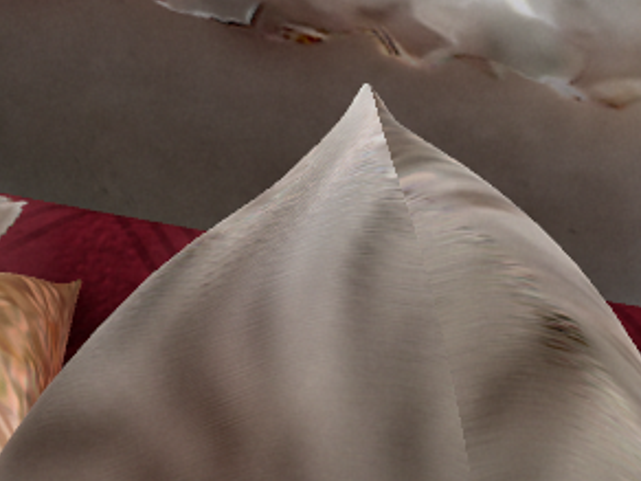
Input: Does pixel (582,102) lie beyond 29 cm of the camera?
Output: yep
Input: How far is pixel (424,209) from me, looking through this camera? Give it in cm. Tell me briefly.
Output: Close to 9.5 cm.
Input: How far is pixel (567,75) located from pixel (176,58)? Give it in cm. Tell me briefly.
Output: Roughly 20.3 cm.
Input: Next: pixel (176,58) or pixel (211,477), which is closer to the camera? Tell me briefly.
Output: Closer: pixel (211,477)
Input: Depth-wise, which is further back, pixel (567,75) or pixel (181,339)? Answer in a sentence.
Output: It's pixel (567,75).
